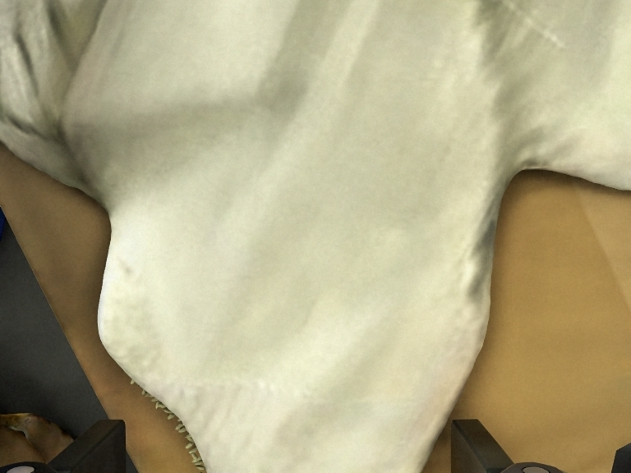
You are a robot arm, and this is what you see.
[request] What's the depth to the spot at (110, 219)?
[reply] approximately 18.1 centimeters
[request] Length of the straight line joining the spot at (224, 370) and the spot at (213, 398)?
[reply] approximately 0.7 centimeters
[request] How far away does the spot at (109, 290) sit from the point where this was shot?
[reply] approximately 17.0 centimeters
[request] Camera-to-spot at (193, 227) range?
[reply] approximately 16.6 centimeters
[request] The spot at (48, 461) is less than 80 centimeters from camera, true? (Y/N)
[reply] Y
